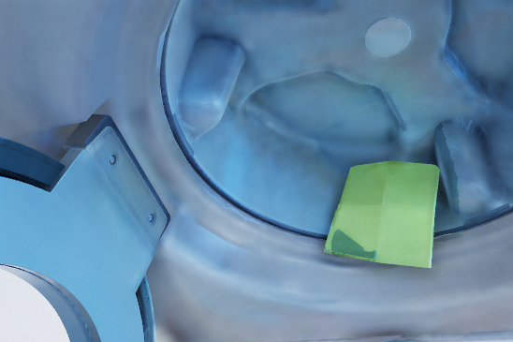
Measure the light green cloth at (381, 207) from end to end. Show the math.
True size ≈ 7.0 cm
Edge pixels: (377, 262), (386, 161)
Size in pixels = √((386 − 377)² + (262 − 161)²) = 101 px
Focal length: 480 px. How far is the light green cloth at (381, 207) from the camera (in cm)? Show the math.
Depth = focal length × true size ÷ size in pixels = 480 × 7.0 ÷ 101 = 33.3 cm
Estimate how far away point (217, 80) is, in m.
0.27
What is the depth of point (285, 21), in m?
0.28
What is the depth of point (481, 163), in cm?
32.3
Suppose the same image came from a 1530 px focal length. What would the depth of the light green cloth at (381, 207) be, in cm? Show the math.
Depth = focal length × true size ÷ size in pixels = 1530 × 7.0 ÷ 101 = 106.0 cm
